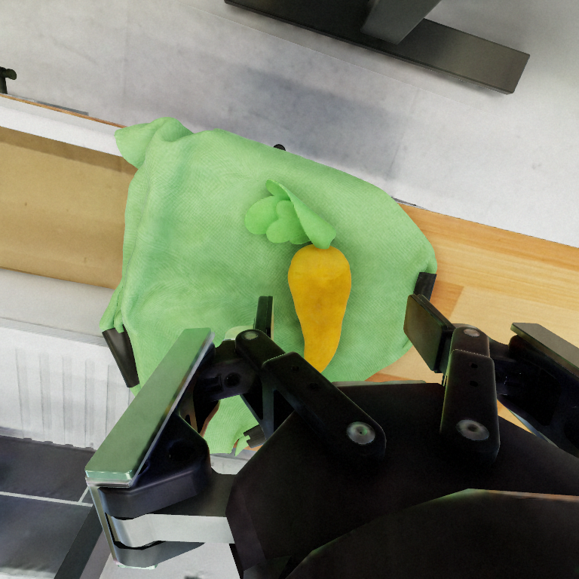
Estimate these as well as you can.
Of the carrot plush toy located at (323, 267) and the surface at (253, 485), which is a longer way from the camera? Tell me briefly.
The carrot plush toy located at (323, 267), by depth.
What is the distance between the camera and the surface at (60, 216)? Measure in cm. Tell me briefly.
Estimated at 31.0 cm.
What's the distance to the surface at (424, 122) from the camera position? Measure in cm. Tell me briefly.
Roughly 71.7 cm from the viewpoint.
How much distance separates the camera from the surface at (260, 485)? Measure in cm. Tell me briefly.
I'd say 6.7 cm.
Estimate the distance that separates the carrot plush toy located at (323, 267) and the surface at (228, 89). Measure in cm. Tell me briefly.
~65.6 cm
